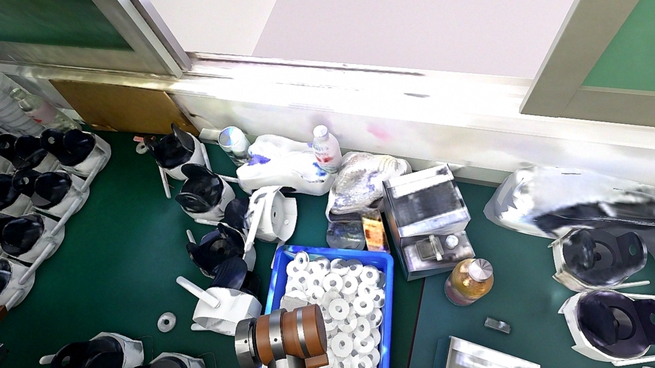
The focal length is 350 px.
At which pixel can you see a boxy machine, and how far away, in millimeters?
(432, 208), 663 millimeters

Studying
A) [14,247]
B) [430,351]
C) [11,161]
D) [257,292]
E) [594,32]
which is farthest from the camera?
[11,161]

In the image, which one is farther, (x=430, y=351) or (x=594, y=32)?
(x=430, y=351)

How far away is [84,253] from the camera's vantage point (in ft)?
3.059

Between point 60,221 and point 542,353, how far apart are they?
3.843 ft

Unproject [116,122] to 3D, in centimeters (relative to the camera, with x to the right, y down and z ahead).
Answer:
(-63.3, -18.5, 106.4)

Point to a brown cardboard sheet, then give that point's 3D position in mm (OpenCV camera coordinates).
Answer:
[97,109], at (-669, -218, 1031)

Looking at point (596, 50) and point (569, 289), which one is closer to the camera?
point (596, 50)

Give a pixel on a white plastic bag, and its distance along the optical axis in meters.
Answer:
[362,173], 0.807 meters

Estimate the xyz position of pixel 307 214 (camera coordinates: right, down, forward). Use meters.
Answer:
(-0.050, 0.077, 0.875)

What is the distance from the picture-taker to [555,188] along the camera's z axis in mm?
713

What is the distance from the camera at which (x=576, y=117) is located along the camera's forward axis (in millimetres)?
658

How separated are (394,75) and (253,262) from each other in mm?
538

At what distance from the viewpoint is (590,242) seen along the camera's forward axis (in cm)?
61.9

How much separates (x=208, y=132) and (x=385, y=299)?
666 millimetres

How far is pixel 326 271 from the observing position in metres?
0.734

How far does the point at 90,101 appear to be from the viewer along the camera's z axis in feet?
3.316

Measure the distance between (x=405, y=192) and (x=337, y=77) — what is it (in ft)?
1.006

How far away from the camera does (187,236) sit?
904 mm

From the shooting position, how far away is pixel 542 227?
72.5 cm
